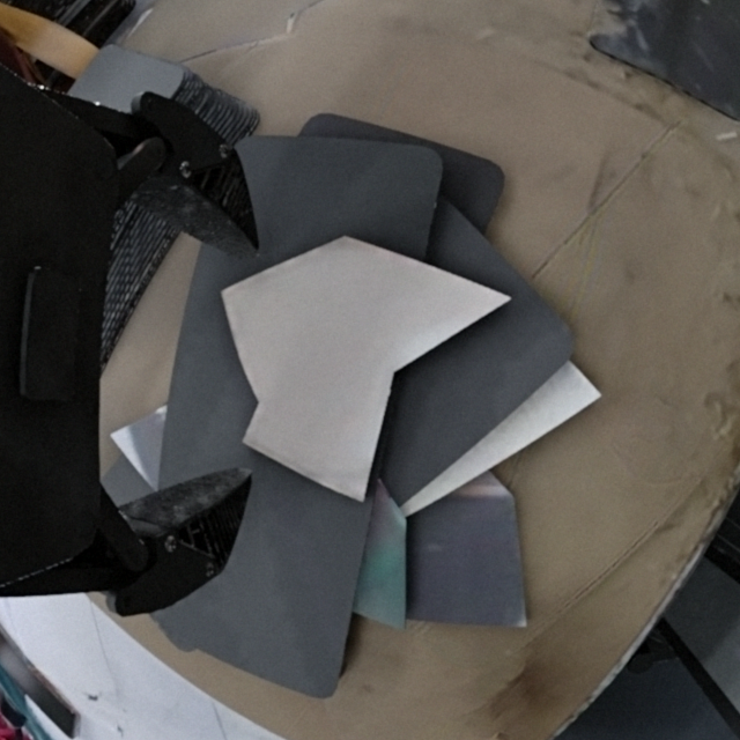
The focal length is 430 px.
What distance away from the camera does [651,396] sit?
171 mm

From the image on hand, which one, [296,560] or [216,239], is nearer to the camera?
[216,239]

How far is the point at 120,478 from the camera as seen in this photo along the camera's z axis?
0.219 meters

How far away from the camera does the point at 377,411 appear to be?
17.5 cm

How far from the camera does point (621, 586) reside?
17.4 centimetres

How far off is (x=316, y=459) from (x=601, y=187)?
0.187 metres

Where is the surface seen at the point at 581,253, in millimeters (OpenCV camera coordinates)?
(99, -54, 178)

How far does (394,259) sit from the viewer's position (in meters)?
0.173

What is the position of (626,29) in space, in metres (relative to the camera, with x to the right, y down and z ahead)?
(0.150, -0.205, 0.164)

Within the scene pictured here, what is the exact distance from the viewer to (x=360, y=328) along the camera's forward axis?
17.6cm

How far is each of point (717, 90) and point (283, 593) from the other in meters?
0.372

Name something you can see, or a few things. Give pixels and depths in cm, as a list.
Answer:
- dark grey mat (717, 26): 14.8 cm

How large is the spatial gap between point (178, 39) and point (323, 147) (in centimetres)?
19.1

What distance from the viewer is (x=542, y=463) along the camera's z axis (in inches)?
7.19

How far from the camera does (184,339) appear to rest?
0.202 meters

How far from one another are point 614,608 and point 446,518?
0.108 m
